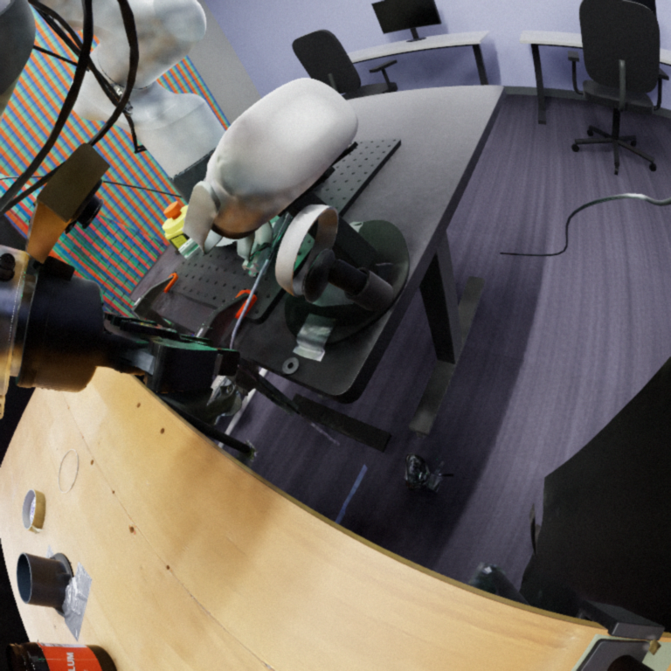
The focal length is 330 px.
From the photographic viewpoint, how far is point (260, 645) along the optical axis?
0.179 metres

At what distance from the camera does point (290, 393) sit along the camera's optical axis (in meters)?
1.383

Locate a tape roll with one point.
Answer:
(26,509)

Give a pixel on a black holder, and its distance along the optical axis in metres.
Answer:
(58,565), 0.265 metres

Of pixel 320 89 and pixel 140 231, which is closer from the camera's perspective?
pixel 320 89

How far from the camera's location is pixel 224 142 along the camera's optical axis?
208 millimetres

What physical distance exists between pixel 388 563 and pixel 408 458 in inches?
33.22

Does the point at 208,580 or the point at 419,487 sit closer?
the point at 208,580

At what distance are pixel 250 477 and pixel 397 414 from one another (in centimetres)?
94.2

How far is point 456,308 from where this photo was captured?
35.78 inches

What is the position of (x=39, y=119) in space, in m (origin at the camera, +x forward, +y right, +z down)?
(0.585, -0.971, -0.710)

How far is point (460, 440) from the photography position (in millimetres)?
1011

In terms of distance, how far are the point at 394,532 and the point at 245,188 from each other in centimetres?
105.5

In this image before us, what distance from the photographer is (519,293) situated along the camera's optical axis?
1.219m

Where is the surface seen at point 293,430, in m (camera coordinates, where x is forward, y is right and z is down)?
(1.275, -0.167, 0.382)

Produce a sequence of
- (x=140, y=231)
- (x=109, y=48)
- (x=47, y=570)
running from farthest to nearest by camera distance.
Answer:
(x=140, y=231), (x=47, y=570), (x=109, y=48)

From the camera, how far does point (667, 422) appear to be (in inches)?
8.88

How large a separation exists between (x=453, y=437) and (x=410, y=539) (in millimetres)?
373

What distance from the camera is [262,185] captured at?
221mm
